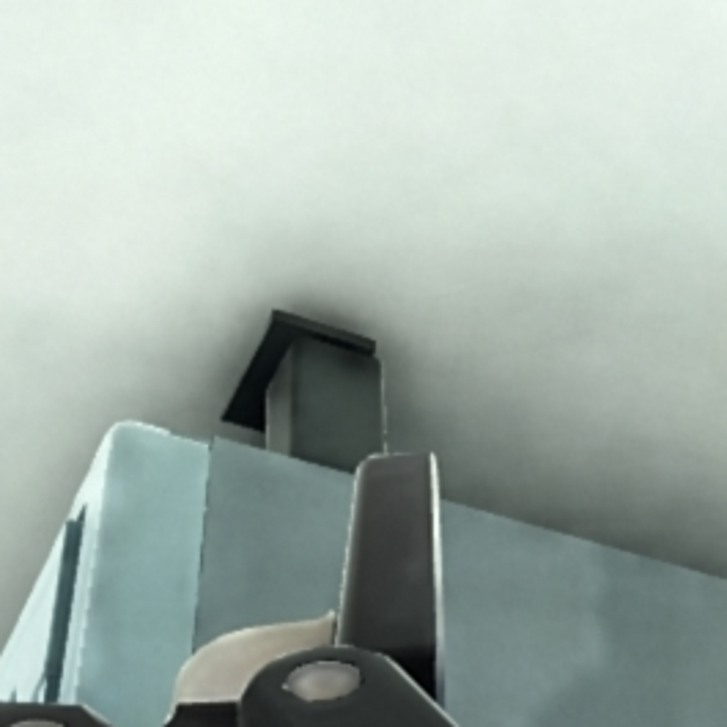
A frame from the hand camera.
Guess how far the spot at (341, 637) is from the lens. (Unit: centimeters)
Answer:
roughly 13.3 centimeters
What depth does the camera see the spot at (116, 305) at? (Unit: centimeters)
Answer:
roughly 31.6 centimeters
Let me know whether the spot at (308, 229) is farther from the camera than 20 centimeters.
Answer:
yes
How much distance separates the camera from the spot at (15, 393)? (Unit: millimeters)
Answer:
roughly 333 millimeters
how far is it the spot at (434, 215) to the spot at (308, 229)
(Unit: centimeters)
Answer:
roughly 2.1 centimeters
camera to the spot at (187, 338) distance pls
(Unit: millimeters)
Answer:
roughly 322 millimeters
